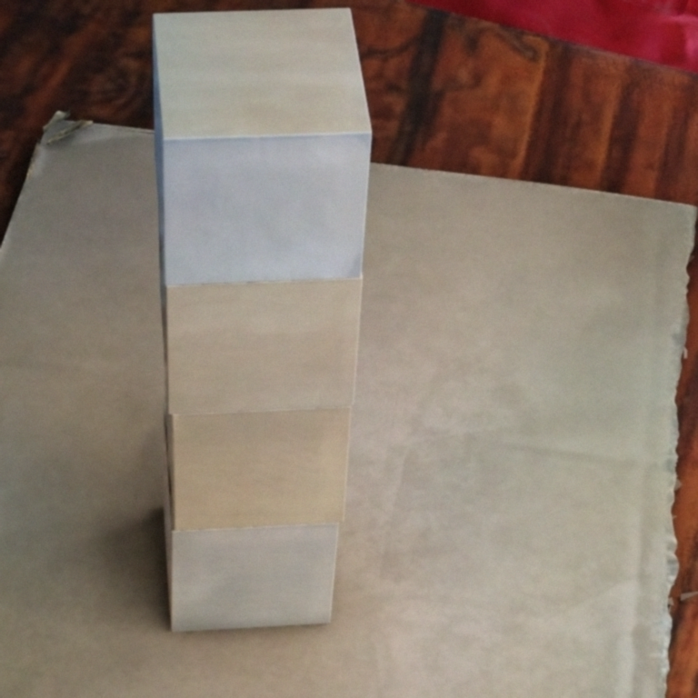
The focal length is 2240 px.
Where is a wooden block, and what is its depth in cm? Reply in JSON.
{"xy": [290, 331], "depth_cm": 70.5}
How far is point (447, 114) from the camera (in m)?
1.03
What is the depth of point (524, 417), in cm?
89.5
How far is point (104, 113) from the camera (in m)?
1.02
